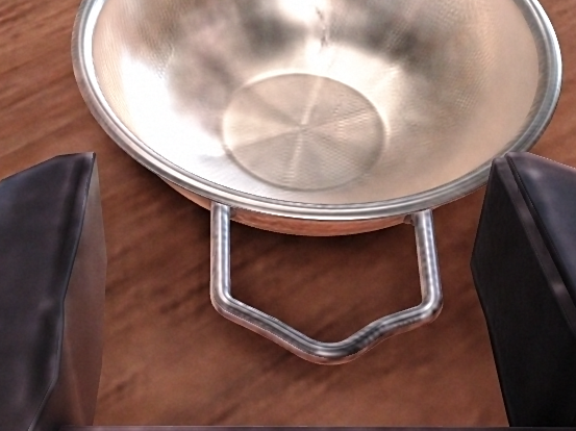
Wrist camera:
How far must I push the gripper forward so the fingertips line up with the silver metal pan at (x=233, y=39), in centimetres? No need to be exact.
9
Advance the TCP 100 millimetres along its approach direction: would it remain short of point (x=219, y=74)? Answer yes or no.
no
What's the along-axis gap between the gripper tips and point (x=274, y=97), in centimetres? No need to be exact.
8
